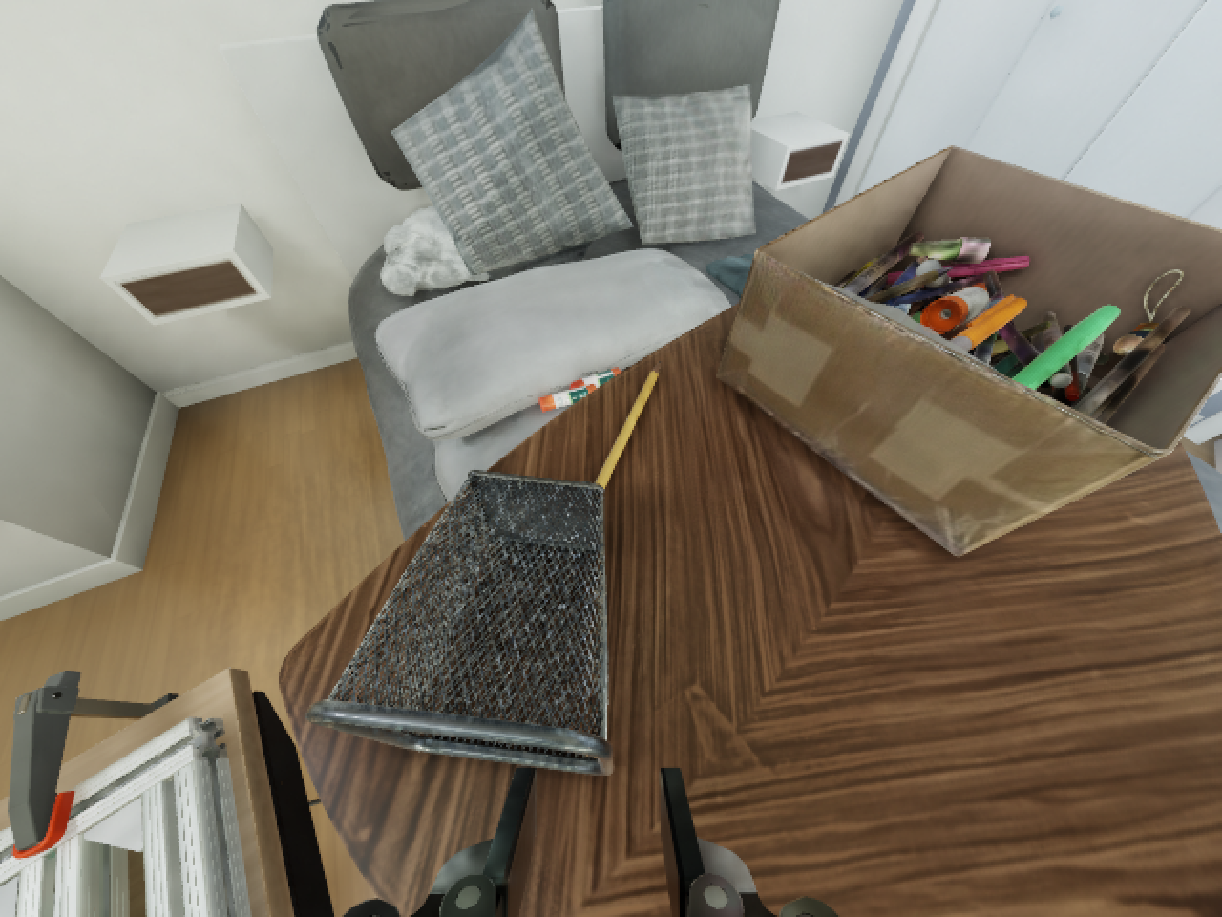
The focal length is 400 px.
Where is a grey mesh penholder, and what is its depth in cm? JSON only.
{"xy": [585, 744], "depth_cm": 11.5}
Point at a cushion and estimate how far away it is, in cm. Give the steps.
Position in the image: (543, 199)
Endpoints: (433, 202), (576, 124)
Size in the image = sqrt((576 - 433)^2 + (202 - 124)^2) = 163 px
True size ≈ 42.6 cm
Depth = focal length * true size / size in the image = 400 * 42.6 / 163 = 104.5 cm
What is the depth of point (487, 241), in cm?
107.2
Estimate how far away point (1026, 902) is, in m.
0.161
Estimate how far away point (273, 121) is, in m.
1.140
